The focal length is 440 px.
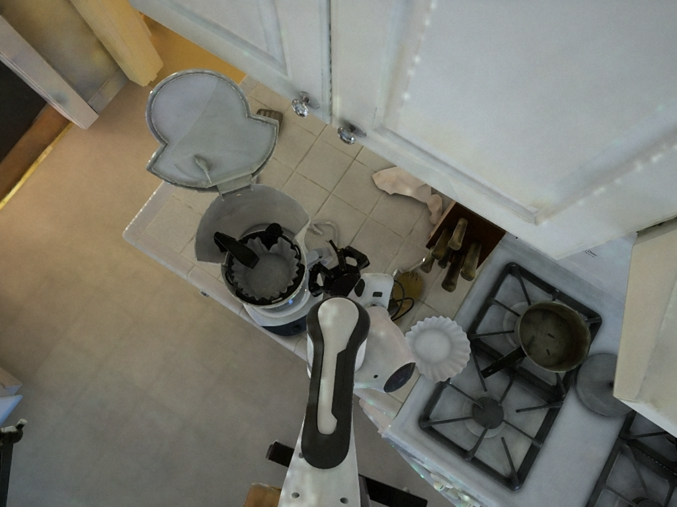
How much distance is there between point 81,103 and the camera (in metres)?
2.018

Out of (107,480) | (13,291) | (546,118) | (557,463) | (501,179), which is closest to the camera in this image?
(546,118)

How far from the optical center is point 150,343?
75.78 inches

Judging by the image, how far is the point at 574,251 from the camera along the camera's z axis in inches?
22.39

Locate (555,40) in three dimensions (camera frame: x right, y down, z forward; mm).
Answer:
(153, -151, 312)

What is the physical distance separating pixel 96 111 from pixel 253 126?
1797mm

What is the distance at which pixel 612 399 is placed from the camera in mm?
1008

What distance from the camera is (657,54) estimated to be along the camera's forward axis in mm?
279

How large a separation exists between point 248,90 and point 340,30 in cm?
80.6

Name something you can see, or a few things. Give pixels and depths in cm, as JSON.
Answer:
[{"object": "grate", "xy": [471, 331], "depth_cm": 105.3}, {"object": "saucepan", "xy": [567, 340], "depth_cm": 103.4}, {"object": "stove", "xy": [516, 376], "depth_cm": 101.1}]

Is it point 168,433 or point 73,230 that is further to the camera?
point 73,230

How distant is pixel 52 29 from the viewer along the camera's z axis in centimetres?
171.9

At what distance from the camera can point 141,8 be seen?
0.671 meters

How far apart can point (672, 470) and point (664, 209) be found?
91.2 cm

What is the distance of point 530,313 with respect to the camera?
41.42 inches

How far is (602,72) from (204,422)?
191.3 cm

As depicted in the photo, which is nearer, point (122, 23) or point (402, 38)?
point (402, 38)

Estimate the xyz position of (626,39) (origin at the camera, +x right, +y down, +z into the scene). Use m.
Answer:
(0.184, -0.137, 0.282)
